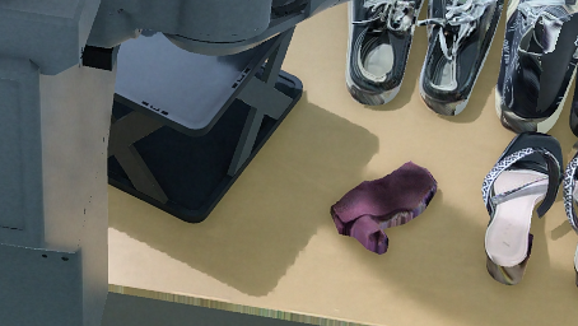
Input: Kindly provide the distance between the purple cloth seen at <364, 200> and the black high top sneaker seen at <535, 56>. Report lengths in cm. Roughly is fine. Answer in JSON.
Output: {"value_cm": 27}
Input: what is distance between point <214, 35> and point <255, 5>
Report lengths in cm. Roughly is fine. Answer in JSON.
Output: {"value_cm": 5}
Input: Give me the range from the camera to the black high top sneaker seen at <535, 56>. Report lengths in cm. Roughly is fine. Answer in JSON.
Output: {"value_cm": 392}
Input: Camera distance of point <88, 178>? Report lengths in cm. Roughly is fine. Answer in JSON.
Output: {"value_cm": 346}
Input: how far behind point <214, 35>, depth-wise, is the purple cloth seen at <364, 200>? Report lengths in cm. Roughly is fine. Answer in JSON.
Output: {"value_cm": 71}
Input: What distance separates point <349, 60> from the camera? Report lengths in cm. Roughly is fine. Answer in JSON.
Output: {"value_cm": 404}
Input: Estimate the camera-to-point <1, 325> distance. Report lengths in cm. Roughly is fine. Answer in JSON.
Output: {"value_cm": 361}
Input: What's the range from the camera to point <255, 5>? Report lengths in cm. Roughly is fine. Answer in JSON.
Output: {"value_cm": 320}
